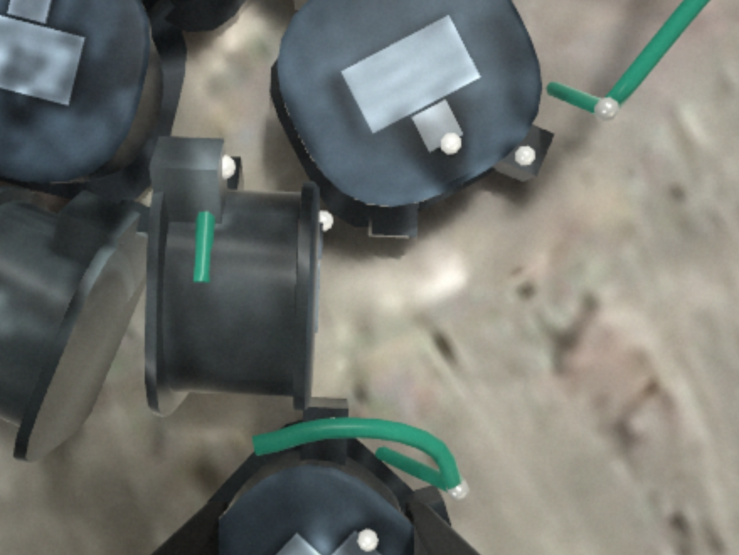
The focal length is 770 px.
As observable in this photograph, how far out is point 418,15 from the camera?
0.10 metres

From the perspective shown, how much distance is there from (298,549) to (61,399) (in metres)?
0.04

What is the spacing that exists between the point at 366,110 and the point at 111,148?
0.04 meters

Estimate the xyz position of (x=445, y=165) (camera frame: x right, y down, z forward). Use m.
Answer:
(0.010, -0.015, 0.106)

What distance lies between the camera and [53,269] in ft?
0.32

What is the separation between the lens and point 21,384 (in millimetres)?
96

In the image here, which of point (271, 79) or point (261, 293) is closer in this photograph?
point (261, 293)

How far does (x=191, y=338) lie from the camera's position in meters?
0.10

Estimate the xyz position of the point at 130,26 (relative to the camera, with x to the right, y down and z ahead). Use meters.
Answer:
(-0.032, -0.034, 0.103)

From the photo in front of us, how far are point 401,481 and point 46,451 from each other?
0.182 feet

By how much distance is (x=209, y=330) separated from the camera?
9.7cm

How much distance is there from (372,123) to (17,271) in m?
0.05

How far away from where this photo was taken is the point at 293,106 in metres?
0.10

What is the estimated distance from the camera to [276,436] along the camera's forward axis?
92mm

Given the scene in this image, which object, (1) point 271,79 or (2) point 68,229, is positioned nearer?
(2) point 68,229

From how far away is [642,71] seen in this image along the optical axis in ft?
0.32

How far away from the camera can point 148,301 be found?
9.4cm

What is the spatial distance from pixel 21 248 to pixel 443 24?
0.06 m

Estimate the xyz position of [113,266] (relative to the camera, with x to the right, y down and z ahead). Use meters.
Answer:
(-0.034, -0.001, 0.100)

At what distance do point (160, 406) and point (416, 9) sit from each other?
6.3 centimetres
